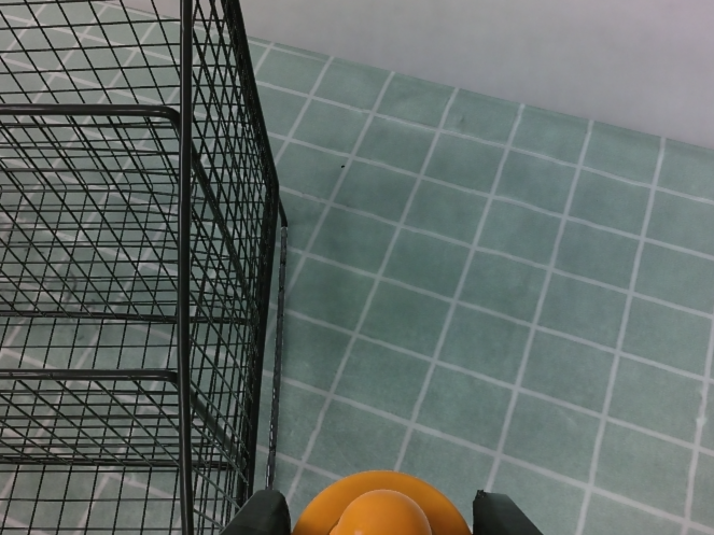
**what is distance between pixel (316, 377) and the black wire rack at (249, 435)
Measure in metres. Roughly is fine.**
0.07 metres.

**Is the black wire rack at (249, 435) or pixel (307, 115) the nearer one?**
The black wire rack at (249, 435).

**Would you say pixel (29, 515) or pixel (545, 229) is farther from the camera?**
Pixel (545, 229).

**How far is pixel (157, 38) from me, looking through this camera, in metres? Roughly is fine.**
0.50 metres.

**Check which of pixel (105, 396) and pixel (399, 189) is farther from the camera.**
Pixel (399, 189).

